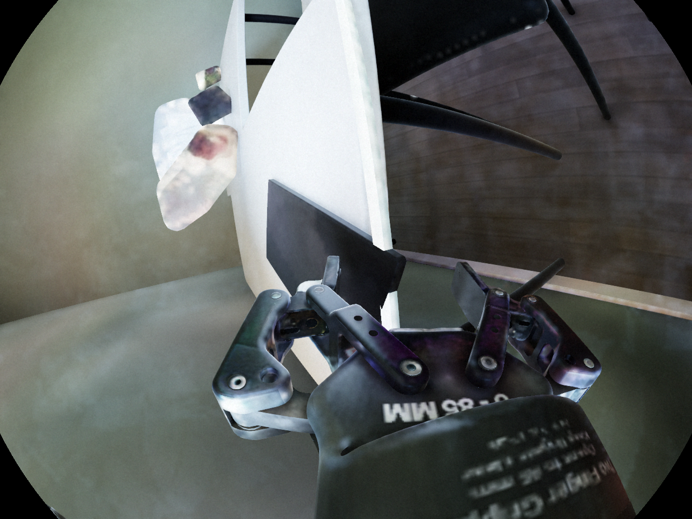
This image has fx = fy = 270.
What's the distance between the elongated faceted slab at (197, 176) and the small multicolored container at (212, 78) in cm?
72.1
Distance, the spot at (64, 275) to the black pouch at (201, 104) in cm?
125.1
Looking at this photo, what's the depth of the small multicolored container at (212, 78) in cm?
82.5
